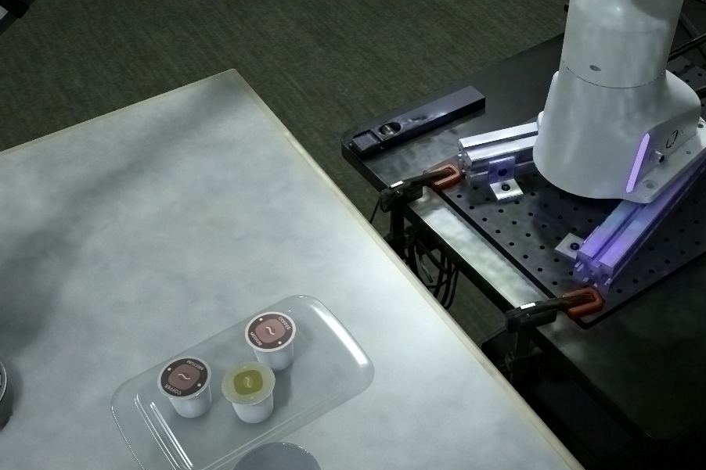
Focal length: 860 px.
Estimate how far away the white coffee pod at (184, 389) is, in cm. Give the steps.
Actual size ≈ 5.9 cm
Opposite edges: (184, 356), (184, 416)
Apparent size = 416 − 356 = 60 px
Distance = focal length × actual size ÷ apparent size = 860 × 5.9 ÷ 60 = 84.6 cm
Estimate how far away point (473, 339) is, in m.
1.853
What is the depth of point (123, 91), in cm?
245.6
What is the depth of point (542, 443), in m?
0.827
